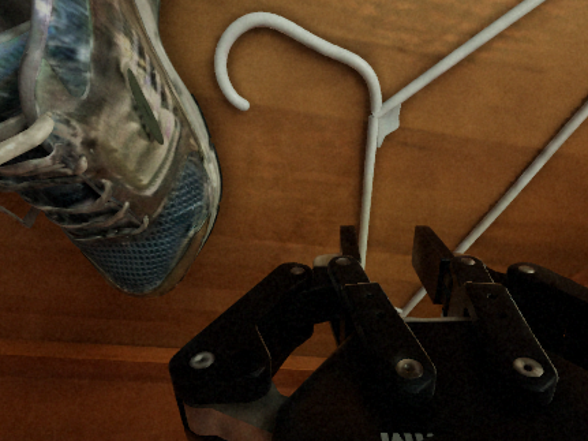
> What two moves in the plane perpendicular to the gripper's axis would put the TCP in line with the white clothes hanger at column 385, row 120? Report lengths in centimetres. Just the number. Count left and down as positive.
[-1.3, -5.2]
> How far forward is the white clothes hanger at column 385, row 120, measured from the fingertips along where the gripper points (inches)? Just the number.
3.3
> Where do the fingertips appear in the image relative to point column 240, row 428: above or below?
above
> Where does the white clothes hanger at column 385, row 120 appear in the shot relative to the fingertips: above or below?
above
